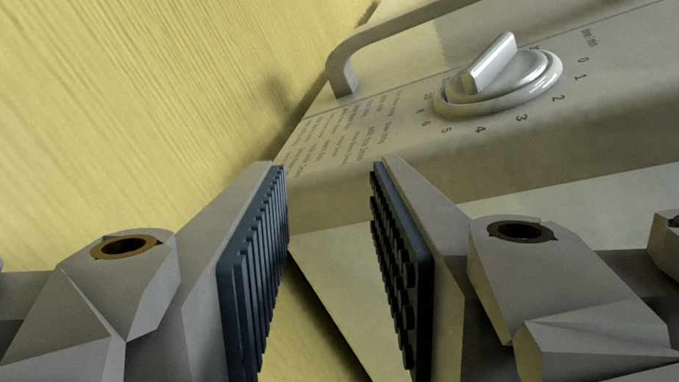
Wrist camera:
Input: How far back from the lens is the surface at (367, 226)?
Output: 8 inches
Input: How far back from the lens is the surface at (44, 121)?
Output: 6 inches
Input: How far back from the lens is the surface at (0, 115)?
Output: 5 inches
Input: How far back from the lens is the surface at (391, 252)?
Output: 3 inches
Input: How far back from the lens is the surface at (546, 29)?
Output: 9 inches
Input: How far back from the lens is the surface at (79, 78)?
Output: 7 inches
